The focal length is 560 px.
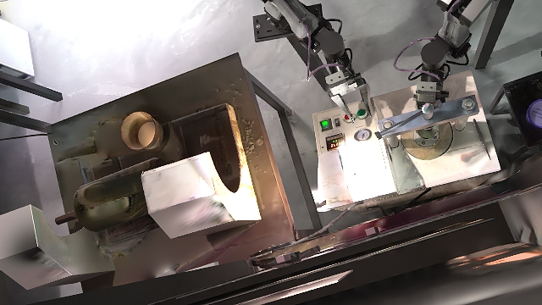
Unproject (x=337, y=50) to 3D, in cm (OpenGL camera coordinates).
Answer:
(15.9, 24.4, -134.2)

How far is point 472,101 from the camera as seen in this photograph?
1.24 metres

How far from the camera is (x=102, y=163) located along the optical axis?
182.7 centimetres

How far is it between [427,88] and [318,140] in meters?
0.34

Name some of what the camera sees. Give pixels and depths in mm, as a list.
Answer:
- open round tan container (138, 130): 1814 mm

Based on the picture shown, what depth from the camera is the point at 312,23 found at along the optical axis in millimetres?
1392

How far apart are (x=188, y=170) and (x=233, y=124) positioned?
0.33 m

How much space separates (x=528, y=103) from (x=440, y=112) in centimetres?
74.8

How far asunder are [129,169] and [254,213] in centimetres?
38.3

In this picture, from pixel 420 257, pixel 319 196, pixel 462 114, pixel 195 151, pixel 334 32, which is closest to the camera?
pixel 462 114

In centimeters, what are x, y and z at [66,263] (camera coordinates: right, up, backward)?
(-56.7, -30.7, -155.7)

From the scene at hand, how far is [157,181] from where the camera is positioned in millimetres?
1418

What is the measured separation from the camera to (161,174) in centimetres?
141.8

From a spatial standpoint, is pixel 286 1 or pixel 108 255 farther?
pixel 108 255

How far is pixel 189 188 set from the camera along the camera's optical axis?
1.40m

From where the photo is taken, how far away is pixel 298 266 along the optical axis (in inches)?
129.73

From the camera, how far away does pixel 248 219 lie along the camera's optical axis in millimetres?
1565

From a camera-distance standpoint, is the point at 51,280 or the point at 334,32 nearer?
the point at 334,32
